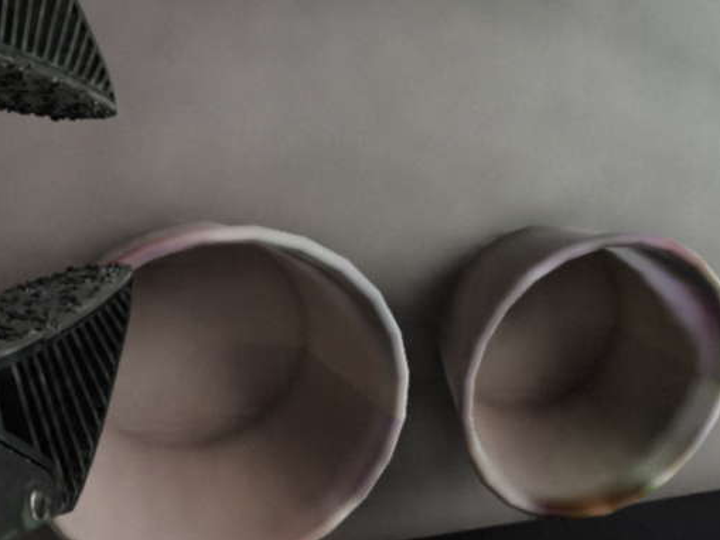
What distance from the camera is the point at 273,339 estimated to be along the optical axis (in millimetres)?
315

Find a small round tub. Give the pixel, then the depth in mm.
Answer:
[599, 412], 340 mm

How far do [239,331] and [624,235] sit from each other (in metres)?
0.10

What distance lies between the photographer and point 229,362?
0.31 metres

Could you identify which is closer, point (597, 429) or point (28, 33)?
point (28, 33)

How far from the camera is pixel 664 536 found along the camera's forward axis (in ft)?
1.16

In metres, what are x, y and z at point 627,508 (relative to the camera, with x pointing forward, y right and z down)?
(0.369, 0.087, 0.078)

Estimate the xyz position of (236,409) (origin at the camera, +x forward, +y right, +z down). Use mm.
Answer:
(319, -33, 38)

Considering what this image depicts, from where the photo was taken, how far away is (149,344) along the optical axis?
1.003ft

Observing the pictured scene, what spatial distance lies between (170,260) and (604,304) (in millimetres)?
130

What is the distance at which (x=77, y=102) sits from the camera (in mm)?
191

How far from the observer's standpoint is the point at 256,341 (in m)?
0.31

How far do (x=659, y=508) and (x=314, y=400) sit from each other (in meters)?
0.13

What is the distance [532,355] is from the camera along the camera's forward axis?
1.124 feet

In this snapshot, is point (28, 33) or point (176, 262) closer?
point (28, 33)

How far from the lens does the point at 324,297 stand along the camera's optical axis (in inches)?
11.63

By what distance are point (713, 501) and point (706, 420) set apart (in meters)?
0.07

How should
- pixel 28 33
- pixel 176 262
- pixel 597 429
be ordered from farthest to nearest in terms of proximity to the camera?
pixel 597 429
pixel 176 262
pixel 28 33
